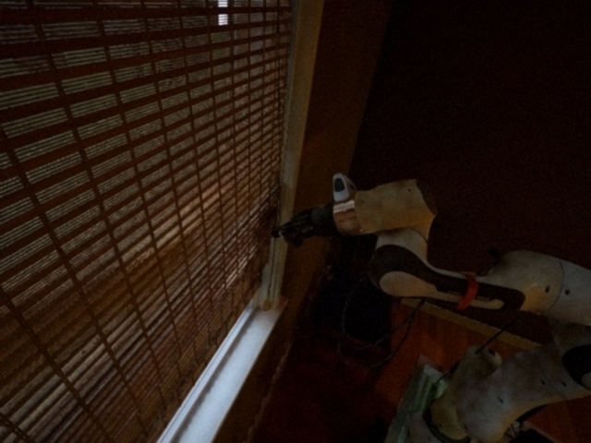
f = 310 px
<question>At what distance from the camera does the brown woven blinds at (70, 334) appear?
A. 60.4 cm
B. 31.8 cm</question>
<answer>B</answer>
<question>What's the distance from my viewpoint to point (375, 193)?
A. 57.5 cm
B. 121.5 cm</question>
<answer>A</answer>
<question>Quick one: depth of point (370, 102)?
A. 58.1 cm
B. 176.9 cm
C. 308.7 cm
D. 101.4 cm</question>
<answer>B</answer>
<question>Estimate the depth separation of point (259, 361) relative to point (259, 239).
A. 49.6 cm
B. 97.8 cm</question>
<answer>A</answer>
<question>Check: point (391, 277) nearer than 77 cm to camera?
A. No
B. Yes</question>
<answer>B</answer>
